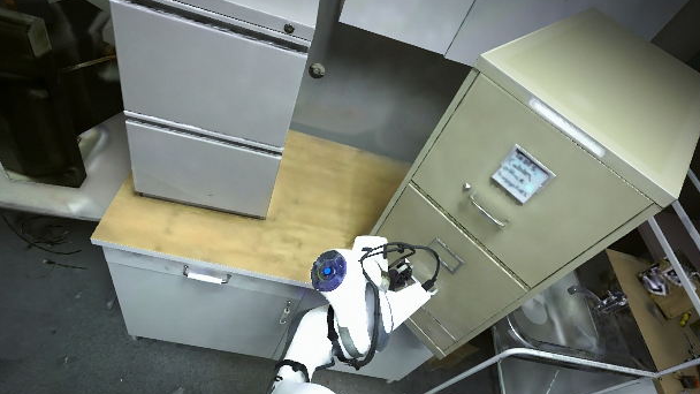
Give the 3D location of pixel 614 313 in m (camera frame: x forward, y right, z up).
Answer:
(1.503, 0.992, -0.438)

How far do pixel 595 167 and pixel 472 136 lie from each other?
21.8 centimetres

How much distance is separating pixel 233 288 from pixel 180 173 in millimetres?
422

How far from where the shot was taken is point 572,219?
0.72 meters

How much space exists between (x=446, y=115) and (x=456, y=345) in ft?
2.09

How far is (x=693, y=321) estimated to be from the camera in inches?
62.99

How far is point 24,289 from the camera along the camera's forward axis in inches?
68.61

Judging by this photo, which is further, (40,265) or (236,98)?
(40,265)

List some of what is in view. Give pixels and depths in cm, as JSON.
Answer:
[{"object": "paper note", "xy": [517, 172], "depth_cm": 74.8}, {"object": "grey cabinet", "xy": [229, 321], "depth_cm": 149.4}]

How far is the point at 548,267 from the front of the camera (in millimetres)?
794

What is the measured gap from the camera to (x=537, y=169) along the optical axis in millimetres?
723

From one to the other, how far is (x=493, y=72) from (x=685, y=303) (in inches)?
61.95

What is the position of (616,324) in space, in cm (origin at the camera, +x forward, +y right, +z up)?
(147.3, 98.0, -46.8)

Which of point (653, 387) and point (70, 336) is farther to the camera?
point (70, 336)

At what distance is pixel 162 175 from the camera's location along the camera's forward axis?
1.09m

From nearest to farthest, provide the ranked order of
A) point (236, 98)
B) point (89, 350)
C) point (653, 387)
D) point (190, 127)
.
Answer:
point (236, 98) → point (190, 127) → point (653, 387) → point (89, 350)

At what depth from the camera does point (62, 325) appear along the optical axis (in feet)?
5.59

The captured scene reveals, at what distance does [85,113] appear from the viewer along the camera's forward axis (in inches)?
56.08
